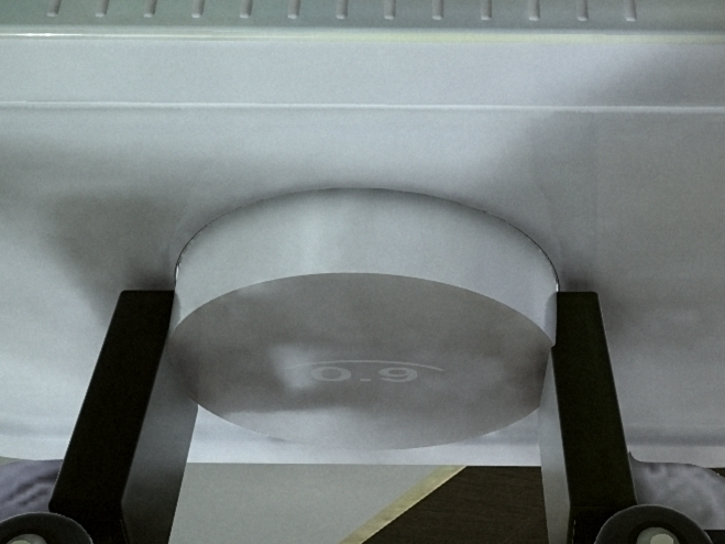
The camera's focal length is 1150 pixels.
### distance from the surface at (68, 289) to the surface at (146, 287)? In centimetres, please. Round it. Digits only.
1

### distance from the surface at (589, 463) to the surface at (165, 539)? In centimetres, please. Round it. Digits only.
5

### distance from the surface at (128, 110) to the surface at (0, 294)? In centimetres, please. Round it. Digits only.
5

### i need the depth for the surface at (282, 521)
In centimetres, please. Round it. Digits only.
40

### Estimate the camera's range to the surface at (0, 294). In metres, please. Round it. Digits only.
0.15

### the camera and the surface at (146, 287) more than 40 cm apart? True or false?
false

